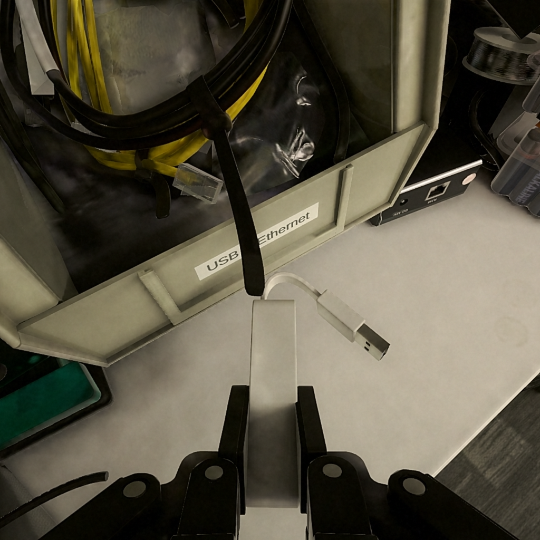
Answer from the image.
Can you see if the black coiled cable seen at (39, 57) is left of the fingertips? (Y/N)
Y
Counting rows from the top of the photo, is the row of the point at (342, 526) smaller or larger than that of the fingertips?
The row number is larger for the point at (342, 526).
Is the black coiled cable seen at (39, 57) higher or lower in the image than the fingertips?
The black coiled cable seen at (39, 57) is higher in the image.
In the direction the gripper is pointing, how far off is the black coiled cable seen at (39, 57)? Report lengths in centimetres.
Something like 6.0 centimetres.
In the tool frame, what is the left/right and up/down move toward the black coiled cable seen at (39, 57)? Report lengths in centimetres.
Shift 10.5 centimetres left and 13.7 centimetres up.
